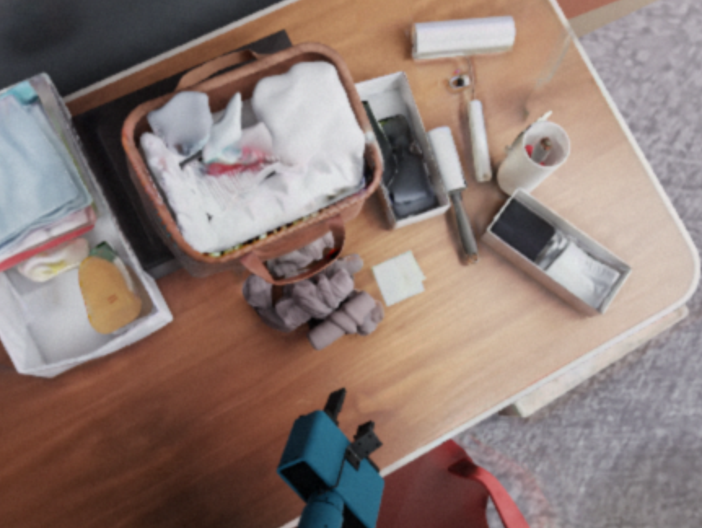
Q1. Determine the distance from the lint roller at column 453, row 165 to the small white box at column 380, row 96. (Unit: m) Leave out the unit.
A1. 0.17

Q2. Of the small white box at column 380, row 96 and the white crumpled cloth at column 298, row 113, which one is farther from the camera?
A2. small white box

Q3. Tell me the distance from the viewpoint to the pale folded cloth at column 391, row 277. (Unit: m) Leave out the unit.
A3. 1.28

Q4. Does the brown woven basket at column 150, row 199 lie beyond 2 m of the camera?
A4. No.

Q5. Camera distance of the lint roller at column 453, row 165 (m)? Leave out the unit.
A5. 1.28

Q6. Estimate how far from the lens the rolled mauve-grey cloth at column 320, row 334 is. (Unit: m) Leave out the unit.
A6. 1.19

